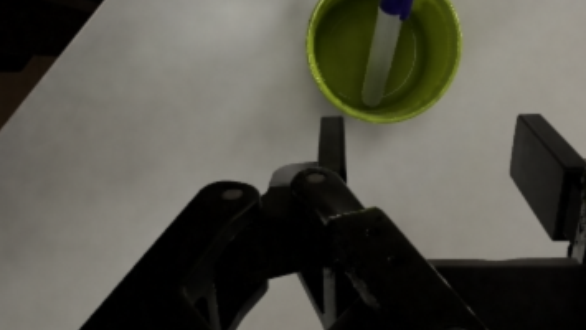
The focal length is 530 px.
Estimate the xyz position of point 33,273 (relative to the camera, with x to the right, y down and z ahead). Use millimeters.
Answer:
(-192, 80, 417)

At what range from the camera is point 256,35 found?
0.380 m

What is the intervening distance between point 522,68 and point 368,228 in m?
0.329

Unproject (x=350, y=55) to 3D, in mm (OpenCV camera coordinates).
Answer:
(41, -78, 372)

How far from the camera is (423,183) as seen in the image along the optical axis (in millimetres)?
392

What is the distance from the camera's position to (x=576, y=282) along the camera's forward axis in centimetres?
8.8

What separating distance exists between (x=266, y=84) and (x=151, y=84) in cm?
8.3

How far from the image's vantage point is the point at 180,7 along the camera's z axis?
38.0cm

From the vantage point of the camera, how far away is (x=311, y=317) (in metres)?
0.412

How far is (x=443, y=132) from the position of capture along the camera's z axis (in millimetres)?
385

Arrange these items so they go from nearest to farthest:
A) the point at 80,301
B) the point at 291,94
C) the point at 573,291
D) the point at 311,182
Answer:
the point at 573,291 < the point at 311,182 < the point at 291,94 < the point at 80,301

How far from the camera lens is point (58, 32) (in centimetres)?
72.1

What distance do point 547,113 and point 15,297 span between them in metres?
0.419

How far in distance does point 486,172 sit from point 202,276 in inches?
13.01

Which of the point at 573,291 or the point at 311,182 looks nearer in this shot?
the point at 573,291

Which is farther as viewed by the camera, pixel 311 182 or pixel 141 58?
pixel 141 58

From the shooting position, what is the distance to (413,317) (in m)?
0.076
